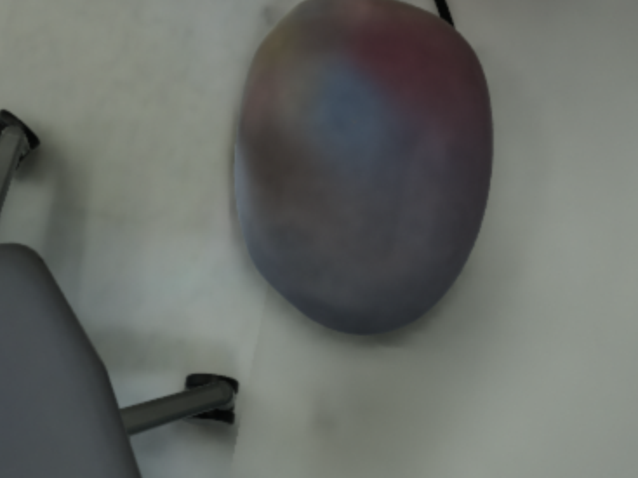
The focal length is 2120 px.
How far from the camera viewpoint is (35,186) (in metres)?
2.542

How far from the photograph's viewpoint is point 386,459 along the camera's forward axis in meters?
2.454

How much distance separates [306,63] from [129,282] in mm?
339

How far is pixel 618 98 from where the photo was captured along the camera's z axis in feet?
8.386

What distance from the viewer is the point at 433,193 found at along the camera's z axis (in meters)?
2.391

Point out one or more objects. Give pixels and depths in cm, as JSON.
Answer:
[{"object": "mottled egg-shaped bag", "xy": [374, 148], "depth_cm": 238.1}]

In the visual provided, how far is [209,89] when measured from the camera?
256.8cm

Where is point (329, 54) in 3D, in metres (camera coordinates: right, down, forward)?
(0.012, -0.210, 2.416)

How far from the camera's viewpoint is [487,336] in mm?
2487

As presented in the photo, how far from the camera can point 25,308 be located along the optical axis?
209.6 cm

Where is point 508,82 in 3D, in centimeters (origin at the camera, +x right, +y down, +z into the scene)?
(23.0, -19.0, 256.3)

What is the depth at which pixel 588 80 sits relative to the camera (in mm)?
2562

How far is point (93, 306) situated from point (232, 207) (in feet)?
0.660
